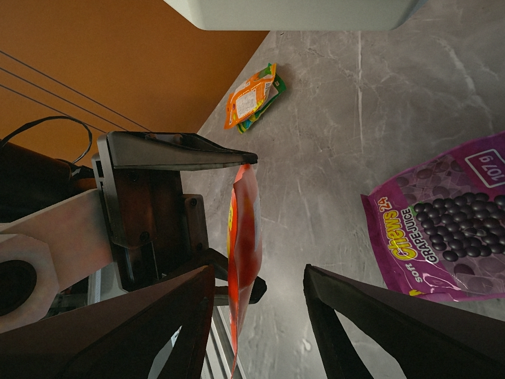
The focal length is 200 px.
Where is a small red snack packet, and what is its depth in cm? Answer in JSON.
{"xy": [241, 245], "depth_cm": 7.9}
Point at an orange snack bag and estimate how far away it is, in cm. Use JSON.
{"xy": [246, 101], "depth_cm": 47.4}
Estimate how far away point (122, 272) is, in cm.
14.6
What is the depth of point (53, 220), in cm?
10.5
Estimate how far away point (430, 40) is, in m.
0.32
